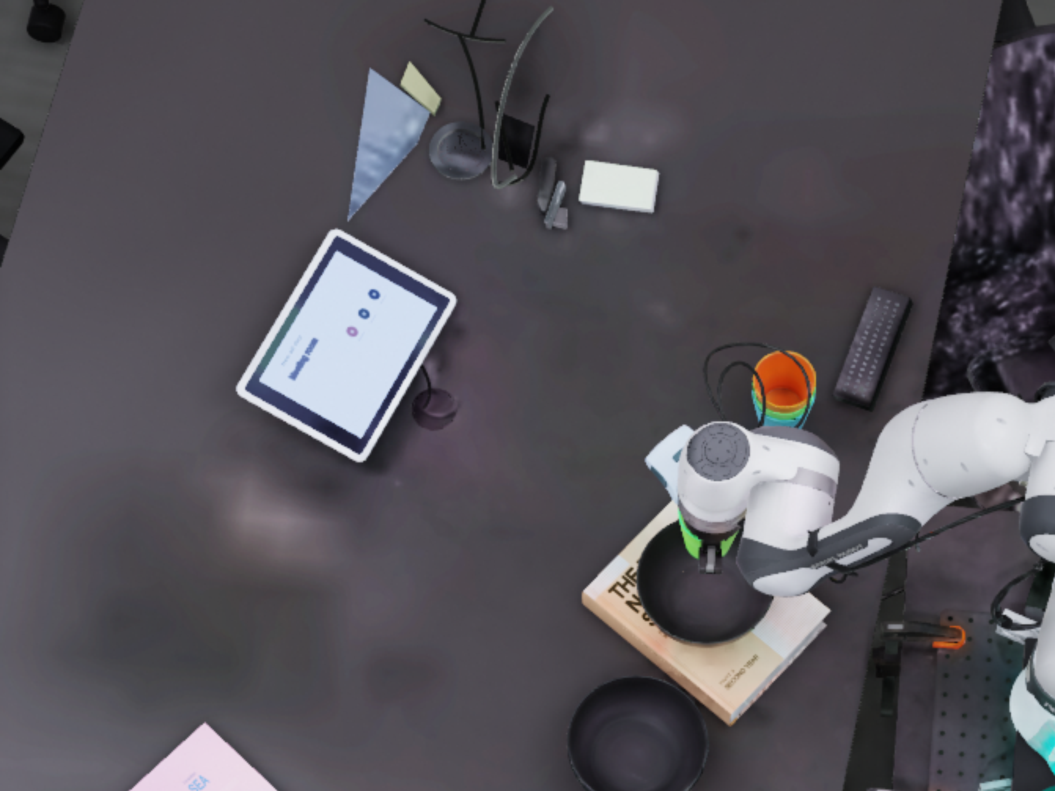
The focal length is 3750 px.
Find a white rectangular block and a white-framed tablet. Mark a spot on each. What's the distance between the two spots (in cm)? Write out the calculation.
White rectangular block: at (642, 191), depth ≈ 490.7 cm
White-framed tablet: at (326, 389), depth ≈ 476.5 cm
Gap in the image plane ≈ 48.2 cm
Depth gap = 490.7 - 476.5 = 14.2 cm
Distance = sqrt(gap in the image plane^2 + depth gap^2) = sqrt(48.2^2 + 14.2^2) = 50.2 cm
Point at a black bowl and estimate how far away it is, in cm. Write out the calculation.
Position in the image: (640, 744)
Edge pixels: (567, 743), (709, 743)
Size in the image = 709 - 567 = 142 px
True size ≈ 17.1 cm
Distance from the camera = focal length * true size / size in the image = 3750 * 17.1 / 142 = 451.6 cm
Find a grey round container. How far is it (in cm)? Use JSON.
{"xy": [453, 147], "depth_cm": 494.5}
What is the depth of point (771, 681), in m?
4.65
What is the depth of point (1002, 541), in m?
4.70
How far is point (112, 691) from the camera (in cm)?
465.2
